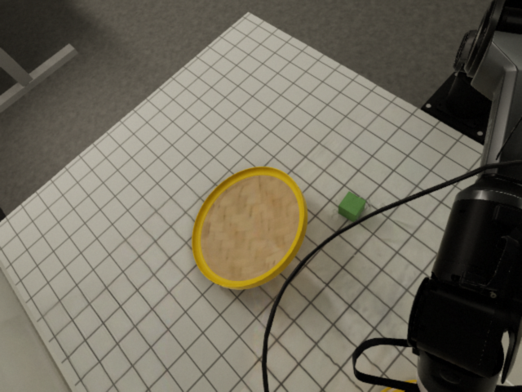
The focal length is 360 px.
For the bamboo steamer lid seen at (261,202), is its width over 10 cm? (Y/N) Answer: Y
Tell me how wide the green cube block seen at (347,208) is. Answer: 3.9 cm
